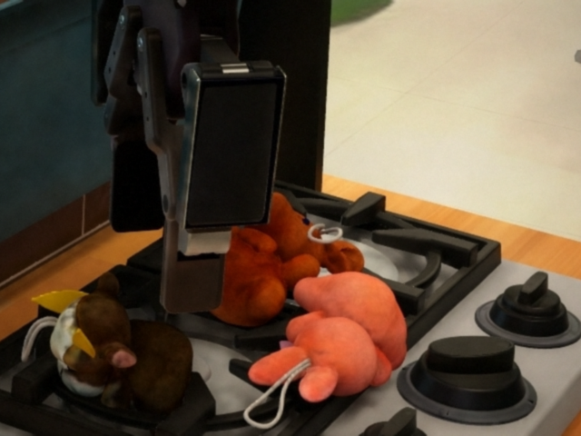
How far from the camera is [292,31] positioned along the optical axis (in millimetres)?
1000

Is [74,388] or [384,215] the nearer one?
[74,388]

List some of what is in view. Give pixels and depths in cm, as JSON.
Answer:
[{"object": "pink plush toy", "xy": [358, 328], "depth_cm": 78.5}, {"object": "brown plush toy", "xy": [162, 368], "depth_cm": 75.2}]

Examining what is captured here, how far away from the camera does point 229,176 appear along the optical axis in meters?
0.655

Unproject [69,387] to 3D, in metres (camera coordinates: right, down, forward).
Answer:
(-0.087, 0.067, 0.762)

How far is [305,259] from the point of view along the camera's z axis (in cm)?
82.9

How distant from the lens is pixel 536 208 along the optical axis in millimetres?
2601

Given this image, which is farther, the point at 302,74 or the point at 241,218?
the point at 302,74

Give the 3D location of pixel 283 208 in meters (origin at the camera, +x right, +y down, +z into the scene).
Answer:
(-0.003, -0.004, 0.831)

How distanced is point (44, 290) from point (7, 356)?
0.380 ft

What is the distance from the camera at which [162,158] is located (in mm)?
681

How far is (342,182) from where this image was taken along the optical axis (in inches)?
42.47

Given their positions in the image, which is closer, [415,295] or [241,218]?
[241,218]

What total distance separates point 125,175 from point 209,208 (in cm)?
10.5

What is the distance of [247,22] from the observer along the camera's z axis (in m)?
1.010

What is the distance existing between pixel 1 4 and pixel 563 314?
29.6 cm

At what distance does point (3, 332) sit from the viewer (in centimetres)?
87.1

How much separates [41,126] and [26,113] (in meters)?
0.017
